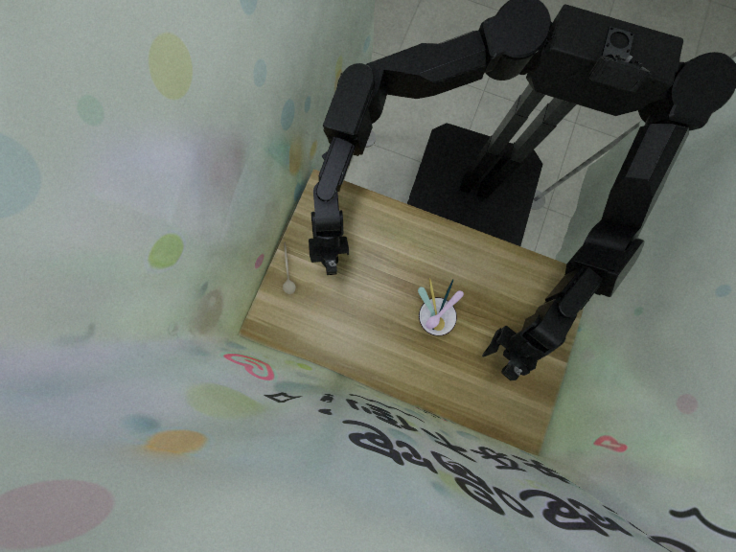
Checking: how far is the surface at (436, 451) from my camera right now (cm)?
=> approx. 53.0 centimeters
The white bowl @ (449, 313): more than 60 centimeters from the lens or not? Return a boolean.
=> true
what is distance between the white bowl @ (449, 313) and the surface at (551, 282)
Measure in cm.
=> approx. 35.9 centimeters
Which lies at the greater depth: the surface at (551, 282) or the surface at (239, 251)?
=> the surface at (551, 282)
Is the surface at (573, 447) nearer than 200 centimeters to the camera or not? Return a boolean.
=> true
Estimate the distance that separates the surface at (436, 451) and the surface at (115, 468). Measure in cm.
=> approx. 45.6 centimeters
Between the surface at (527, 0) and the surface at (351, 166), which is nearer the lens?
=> the surface at (527, 0)
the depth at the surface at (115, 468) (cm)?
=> approx. 25.7 centimeters
